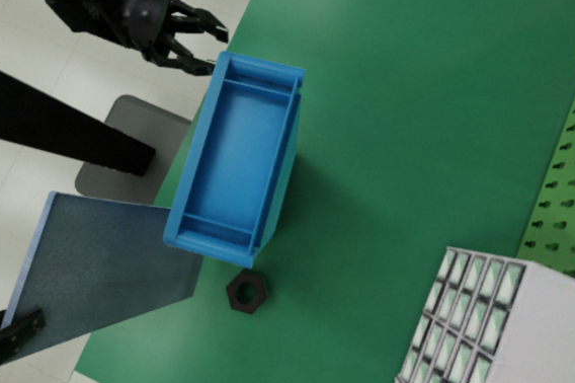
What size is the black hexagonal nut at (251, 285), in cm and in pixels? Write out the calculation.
Actual span ≈ 10.4 cm
Edges: (231, 308), (263, 274)
Span in the image = √((263 − 231)² + (308 − 274)²) = 47 px
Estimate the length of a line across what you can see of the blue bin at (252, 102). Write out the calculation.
Actual span ≈ 22.9 cm
Edges: (212, 257), (267, 60)
Span in the image = √((267 − 212)² + (257 − 60)²) = 205 px
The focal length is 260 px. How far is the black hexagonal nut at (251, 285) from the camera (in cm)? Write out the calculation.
Depth = focal length × actual span ÷ span in the image = 260 × 10.4 ÷ 47 = 57.5 cm
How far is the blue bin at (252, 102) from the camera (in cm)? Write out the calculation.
Depth = focal length × actual span ÷ span in the image = 260 × 22.9 ÷ 205 = 29.0 cm
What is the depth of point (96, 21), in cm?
39.3
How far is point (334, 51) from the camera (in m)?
0.695
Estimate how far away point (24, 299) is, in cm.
28.0
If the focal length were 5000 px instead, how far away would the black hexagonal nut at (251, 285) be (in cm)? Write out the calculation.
Depth = focal length × actual span ÷ span in the image = 5000 × 10.4 ÷ 47 = 1106.4 cm
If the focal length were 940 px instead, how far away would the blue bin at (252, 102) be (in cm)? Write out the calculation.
Depth = focal length × actual span ÷ span in the image = 940 × 22.9 ÷ 205 = 105.0 cm
